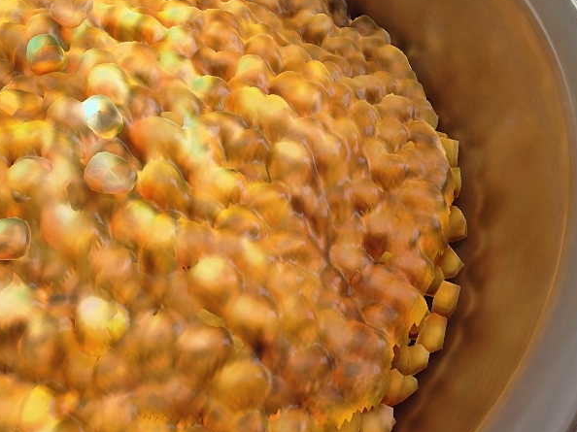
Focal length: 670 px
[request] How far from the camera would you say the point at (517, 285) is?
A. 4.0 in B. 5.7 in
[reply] B. 5.7 in
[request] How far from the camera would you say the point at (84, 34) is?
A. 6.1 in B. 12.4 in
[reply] A. 6.1 in
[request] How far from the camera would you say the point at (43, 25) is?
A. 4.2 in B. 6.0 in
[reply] B. 6.0 in
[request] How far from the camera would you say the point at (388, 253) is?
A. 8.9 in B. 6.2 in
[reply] B. 6.2 in
